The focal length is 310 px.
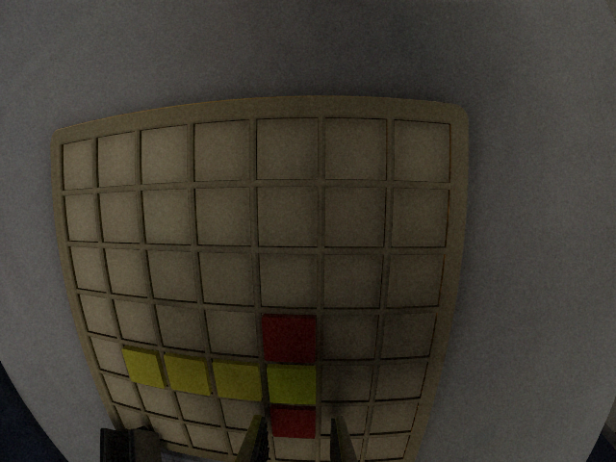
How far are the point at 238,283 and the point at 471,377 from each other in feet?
0.483

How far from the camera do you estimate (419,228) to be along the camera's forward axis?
0.132 m

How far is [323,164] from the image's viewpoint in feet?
0.415

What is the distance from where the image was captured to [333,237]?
0.441 feet

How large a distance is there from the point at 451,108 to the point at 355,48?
0.051 m

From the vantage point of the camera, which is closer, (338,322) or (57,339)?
(338,322)

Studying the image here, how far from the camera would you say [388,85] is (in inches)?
4.91

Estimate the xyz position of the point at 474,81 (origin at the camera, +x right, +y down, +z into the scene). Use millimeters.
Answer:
(81, -73, 121)

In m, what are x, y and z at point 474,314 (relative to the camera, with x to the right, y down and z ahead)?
(0.089, 0.045, 0.145)

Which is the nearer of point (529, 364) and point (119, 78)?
point (119, 78)

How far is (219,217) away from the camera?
135 mm

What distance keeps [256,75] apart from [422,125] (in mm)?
78

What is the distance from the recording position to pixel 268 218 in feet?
0.440

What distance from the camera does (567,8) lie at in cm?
10.4

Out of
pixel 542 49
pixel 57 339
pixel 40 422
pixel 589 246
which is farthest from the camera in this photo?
pixel 40 422

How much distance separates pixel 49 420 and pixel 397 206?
373 mm

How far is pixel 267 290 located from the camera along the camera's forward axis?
0.462ft

